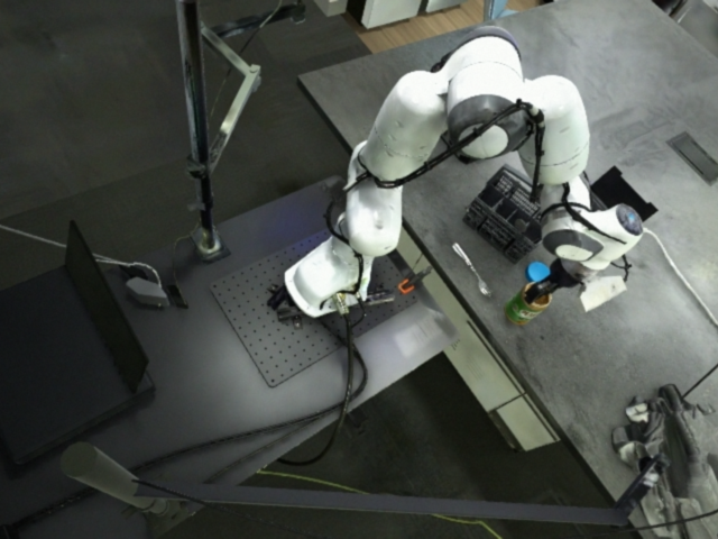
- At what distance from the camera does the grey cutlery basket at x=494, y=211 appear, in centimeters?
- About 143 cm
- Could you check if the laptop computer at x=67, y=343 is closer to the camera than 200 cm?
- Yep
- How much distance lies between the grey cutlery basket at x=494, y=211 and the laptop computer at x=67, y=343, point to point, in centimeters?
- About 110 cm
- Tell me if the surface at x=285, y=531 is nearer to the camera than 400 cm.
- Yep
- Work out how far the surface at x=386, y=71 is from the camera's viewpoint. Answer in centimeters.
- About 180 cm
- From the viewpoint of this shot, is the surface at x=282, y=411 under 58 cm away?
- Nope
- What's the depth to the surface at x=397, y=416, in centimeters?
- About 221 cm
